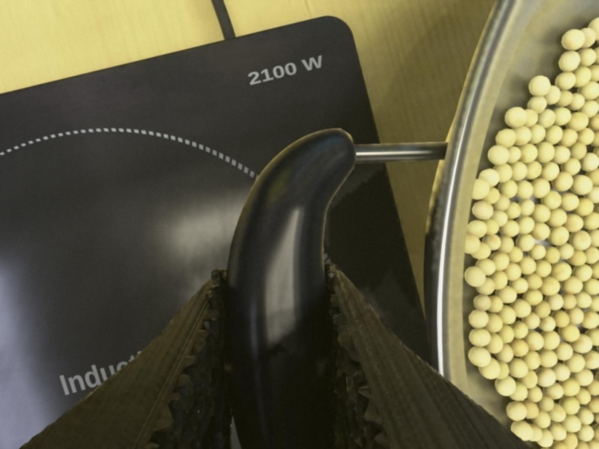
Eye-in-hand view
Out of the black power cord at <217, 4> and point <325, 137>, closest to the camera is point <325, 137>.
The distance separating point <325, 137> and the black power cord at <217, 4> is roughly 16.0 centimetres.
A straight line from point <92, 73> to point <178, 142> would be 4.5 centimetres long.
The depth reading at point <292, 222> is 8.2 centimetres.
